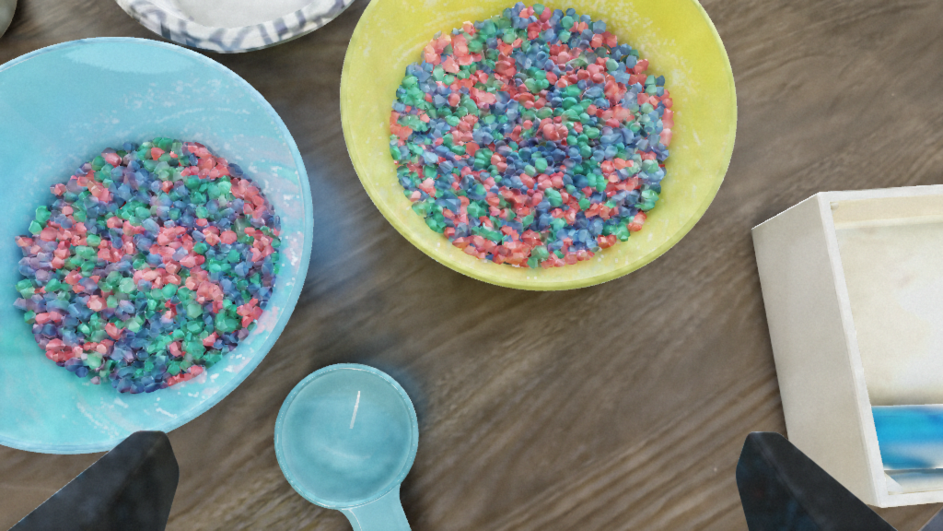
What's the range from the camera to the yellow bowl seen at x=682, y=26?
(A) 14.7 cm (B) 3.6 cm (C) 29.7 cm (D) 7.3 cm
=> C
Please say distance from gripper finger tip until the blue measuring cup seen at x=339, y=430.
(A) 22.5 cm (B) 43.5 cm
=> A
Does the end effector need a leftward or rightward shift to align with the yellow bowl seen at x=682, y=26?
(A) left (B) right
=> B
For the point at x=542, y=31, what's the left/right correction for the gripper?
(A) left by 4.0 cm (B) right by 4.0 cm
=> B
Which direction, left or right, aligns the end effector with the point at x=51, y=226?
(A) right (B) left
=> B
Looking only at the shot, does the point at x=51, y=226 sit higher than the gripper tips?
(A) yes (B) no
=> A
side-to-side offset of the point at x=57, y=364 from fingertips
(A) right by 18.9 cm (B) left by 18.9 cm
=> B
